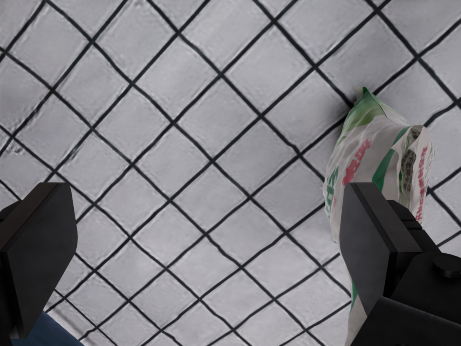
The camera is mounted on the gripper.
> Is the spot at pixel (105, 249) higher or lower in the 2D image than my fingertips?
Lower
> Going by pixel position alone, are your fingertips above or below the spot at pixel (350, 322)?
Above
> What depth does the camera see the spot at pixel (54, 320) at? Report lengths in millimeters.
411 millimeters
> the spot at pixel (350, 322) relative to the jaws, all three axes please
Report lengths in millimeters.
Right 58 millimeters, down 76 millimeters and forward 40 millimeters
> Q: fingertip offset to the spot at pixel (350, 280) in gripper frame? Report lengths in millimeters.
Right 61 millimeters, down 65 millimeters and forward 55 millimeters
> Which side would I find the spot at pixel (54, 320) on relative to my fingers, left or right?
Left
